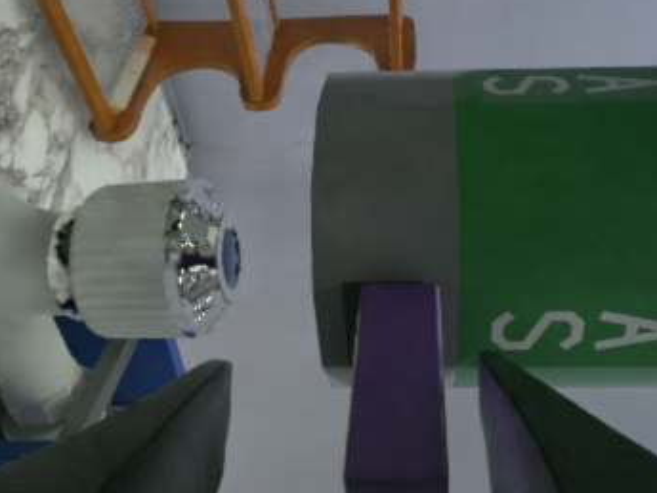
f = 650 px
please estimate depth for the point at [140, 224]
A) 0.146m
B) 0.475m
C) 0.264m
A)
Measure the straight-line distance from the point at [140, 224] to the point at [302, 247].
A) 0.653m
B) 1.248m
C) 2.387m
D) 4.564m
A)
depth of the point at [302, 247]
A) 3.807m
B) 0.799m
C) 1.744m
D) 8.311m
B)
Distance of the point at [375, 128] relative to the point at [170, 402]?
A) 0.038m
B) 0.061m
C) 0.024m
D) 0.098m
B)
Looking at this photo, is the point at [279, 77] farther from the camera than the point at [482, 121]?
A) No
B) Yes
B)
